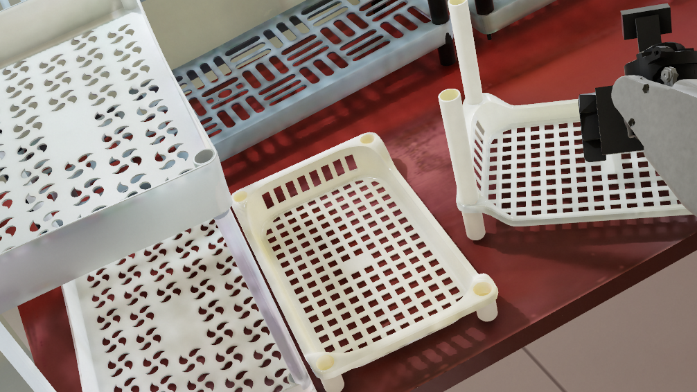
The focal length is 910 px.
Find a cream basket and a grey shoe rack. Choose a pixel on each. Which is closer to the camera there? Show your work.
Cream basket: pixel (461, 275), depth: about 90.2 cm
Grey shoe rack: pixel (436, 7), depth: about 111.9 cm
Compare the depths: 90.2 < 111.9
Closer: cream basket
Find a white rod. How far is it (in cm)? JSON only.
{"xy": [465, 172], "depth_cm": 87.2}
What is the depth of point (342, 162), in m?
1.051
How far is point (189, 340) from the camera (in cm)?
94.9
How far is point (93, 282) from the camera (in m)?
1.058
